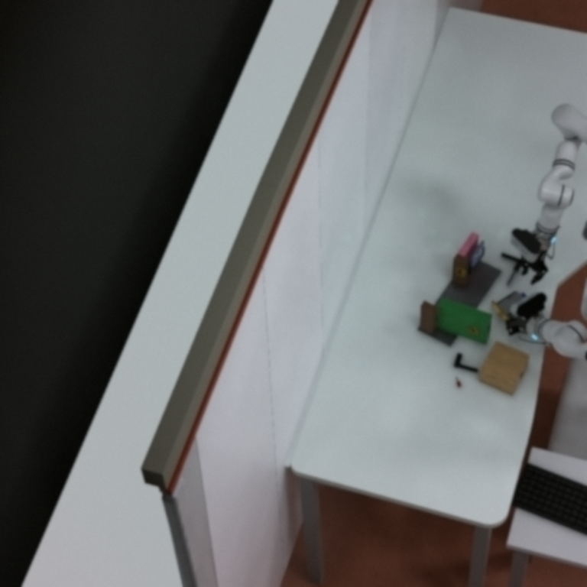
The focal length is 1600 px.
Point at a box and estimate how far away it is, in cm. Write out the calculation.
Location: (500, 366)
Opposite edges: (495, 388), (513, 347)
Apparent size = sqrt((513 - 495)**2 + (388 - 347)**2) = 45 px
True size ~ 11.9 cm
Depth = focal length * true size / apparent size = 1600 * 11.9 / 45 = 423.1 cm
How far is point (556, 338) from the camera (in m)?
4.07
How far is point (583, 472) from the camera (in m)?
4.32
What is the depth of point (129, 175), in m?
3.38
